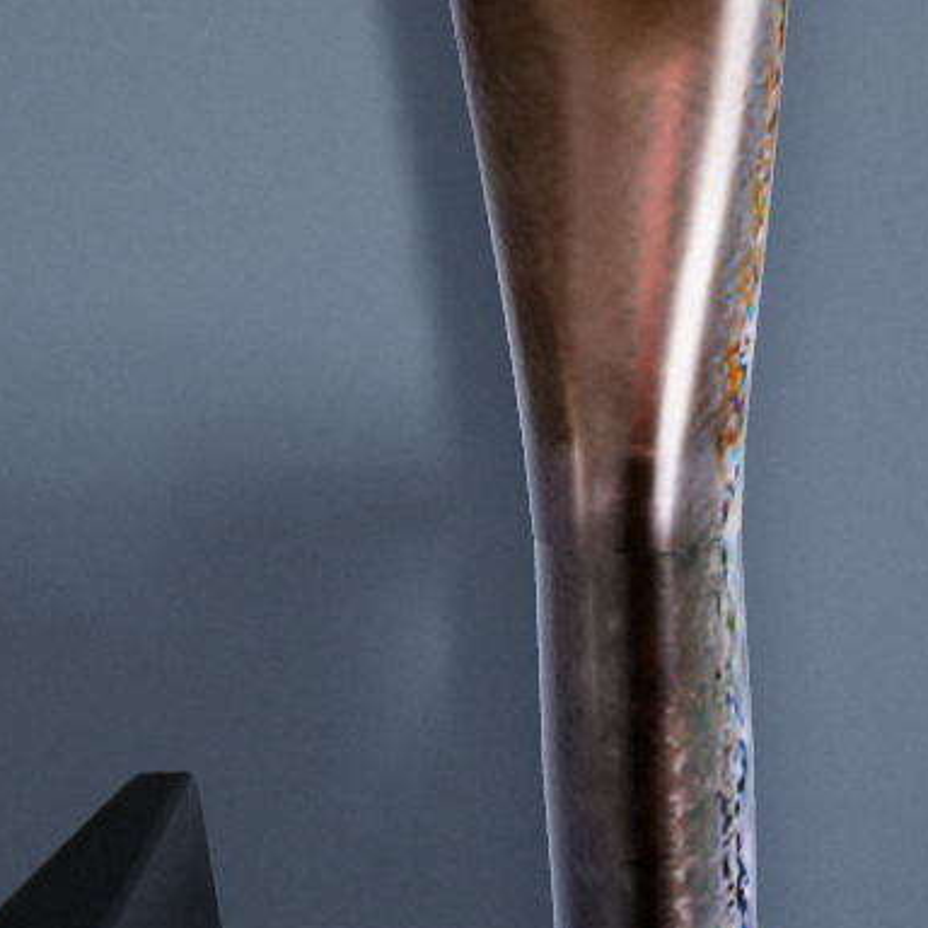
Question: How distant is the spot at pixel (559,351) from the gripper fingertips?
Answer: My estimate: 4.2 cm.

